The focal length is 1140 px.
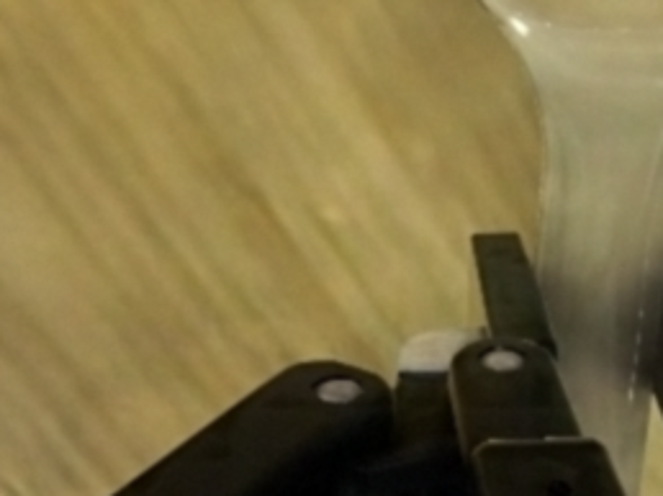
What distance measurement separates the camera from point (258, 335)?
0.271 meters

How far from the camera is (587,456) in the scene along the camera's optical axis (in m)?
0.100

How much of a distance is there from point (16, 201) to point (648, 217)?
161 millimetres

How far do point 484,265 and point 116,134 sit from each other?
0.125 meters

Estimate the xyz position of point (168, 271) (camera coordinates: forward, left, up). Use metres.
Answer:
(0.267, 0.037, -0.005)

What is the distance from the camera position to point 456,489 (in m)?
0.127

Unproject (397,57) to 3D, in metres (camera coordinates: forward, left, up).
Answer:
(0.246, -0.014, 0.041)

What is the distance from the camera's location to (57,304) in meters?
0.271

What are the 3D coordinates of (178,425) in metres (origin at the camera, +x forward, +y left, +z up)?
(0.280, 0.036, -0.043)

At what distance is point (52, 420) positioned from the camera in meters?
0.282

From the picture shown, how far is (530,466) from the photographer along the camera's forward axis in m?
0.098

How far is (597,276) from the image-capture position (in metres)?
0.152

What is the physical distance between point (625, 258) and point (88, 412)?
16.7cm

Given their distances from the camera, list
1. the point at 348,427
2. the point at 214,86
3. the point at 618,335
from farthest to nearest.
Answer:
the point at 214,86, the point at 618,335, the point at 348,427

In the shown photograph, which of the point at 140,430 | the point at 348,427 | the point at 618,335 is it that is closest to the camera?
the point at 348,427

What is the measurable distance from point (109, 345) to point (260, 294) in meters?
0.038

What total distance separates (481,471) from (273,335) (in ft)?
0.566

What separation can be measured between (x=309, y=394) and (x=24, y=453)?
0.605 ft

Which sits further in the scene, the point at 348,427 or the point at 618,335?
the point at 618,335

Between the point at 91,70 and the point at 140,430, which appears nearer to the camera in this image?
the point at 91,70

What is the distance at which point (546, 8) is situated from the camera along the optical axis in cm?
14.0

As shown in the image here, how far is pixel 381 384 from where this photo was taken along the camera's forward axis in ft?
0.397
